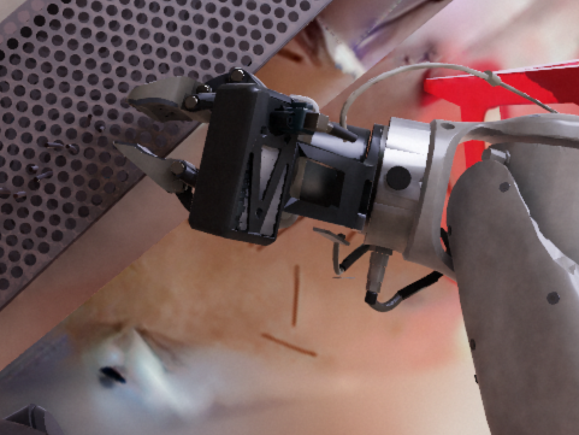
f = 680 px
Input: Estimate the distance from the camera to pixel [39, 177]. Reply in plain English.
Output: The range from the camera to pixel [39, 177] is 0.40 metres.
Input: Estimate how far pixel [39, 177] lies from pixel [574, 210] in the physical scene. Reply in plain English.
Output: The real-world distance between pixel [574, 210] and pixel [39, 177] is approximately 0.30 metres.
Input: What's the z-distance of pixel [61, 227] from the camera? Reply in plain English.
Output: Judging by eye, pixel [61, 227] is 0.45 metres from the camera.
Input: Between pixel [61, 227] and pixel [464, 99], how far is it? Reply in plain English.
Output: The vector from pixel [464, 99] to pixel [61, 227] has a length of 0.78 metres.
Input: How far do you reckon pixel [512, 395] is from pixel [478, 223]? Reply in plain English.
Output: Pixel [478, 223] lies at a distance from pixel [512, 395] of about 0.08 metres.
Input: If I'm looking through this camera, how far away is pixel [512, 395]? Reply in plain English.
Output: Judging by eye, pixel [512, 395] is 0.32 metres from the camera.
